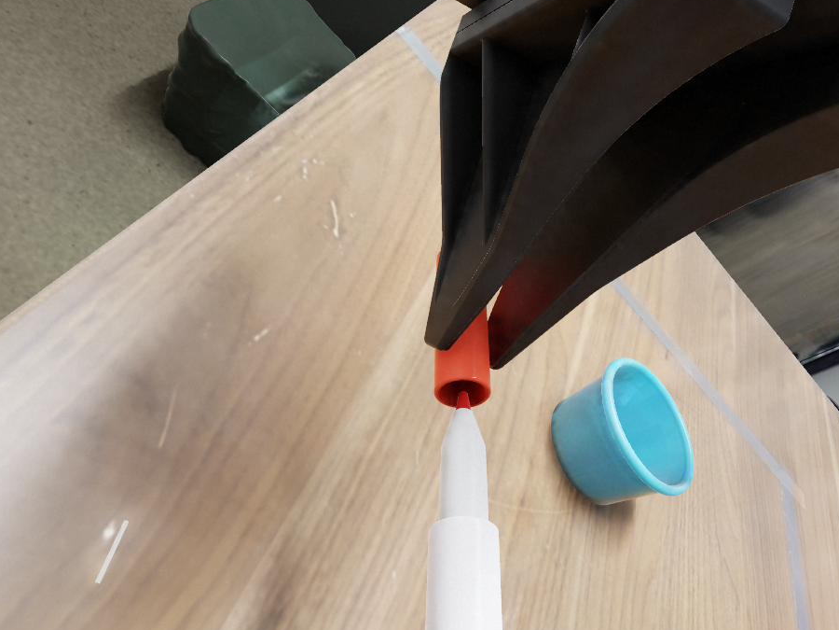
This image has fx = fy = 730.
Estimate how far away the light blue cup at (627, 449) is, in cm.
35.9
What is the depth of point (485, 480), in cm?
17.1
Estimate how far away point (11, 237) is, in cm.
114.5
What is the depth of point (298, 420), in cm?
27.4
